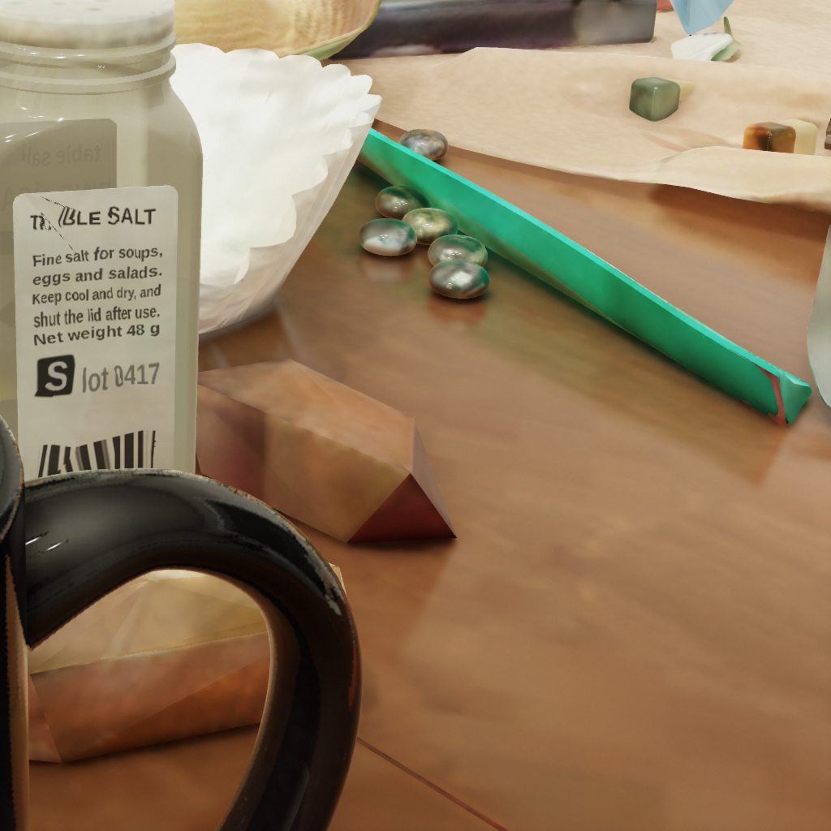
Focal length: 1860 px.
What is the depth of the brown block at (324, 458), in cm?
38.0
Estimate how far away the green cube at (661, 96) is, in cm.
70.9
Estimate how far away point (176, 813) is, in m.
0.292
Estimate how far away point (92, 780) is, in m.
0.298
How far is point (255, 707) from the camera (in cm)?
31.2
